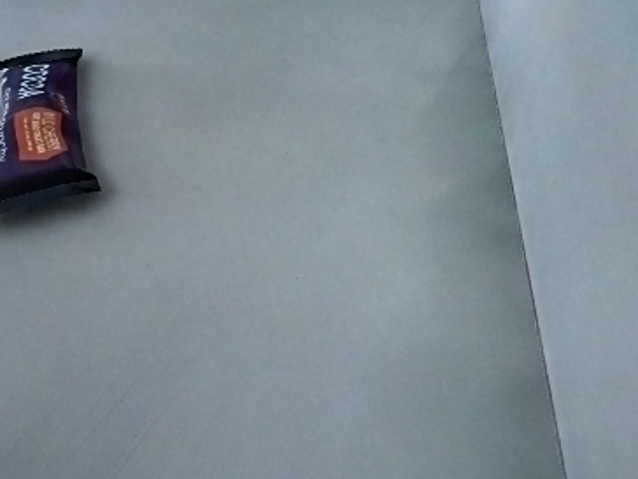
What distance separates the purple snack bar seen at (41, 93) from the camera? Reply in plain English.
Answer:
About 248 mm from the camera.
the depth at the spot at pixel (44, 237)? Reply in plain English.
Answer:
That's 208 mm.
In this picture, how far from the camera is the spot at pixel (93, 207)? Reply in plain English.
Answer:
221 mm.
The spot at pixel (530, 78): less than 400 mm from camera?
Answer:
yes
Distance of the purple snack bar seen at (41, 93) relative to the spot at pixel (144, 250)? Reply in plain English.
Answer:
About 121 mm, straight-line.
